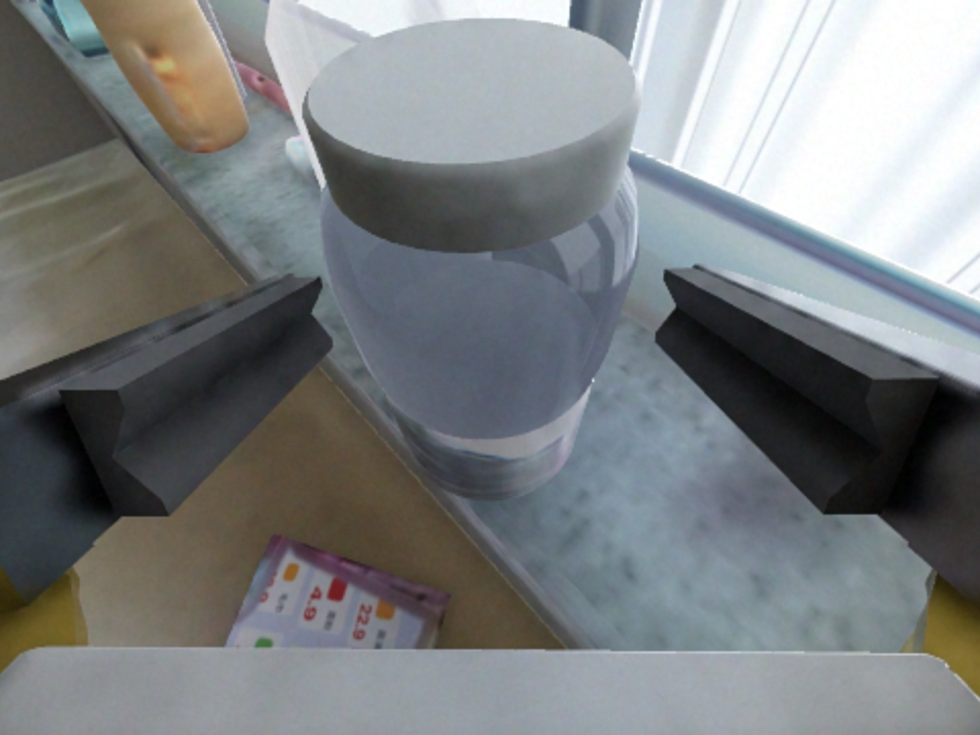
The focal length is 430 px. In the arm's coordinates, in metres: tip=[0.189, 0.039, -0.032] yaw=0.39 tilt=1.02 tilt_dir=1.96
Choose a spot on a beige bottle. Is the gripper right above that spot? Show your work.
Beige bottle: pixel (192, 99)
Going straight down, the gripper lands at: (492, 309)
Gap right in the picture ≈ -0.193 m
Gap up in the picture ≈ 0.205 m
Picture right, in the arm's axes = (cos(yaw), sin(yaw)) = (cos(0.39), sin(0.39)) = (0.925, 0.380)
Picture up, in the arm's axes = (-sin(yaw), cos(yaw)) = (-0.380, 0.925)
Move = gap right × picture right + gap up × picture up = -0.193 × (0.925, 0.380) + 0.205 × (-0.380, 0.925) = (-0.256, 0.116) m
New position = tip + move = (0.189, 0.039) + (-0.256, 0.116) = (-0.067, 0.155) m
Length of the move = √((-0.256)² + 0.116²) = 0.281 m
Lined up (within 0.02 m)? 0.281 ≥ 0.02, so no
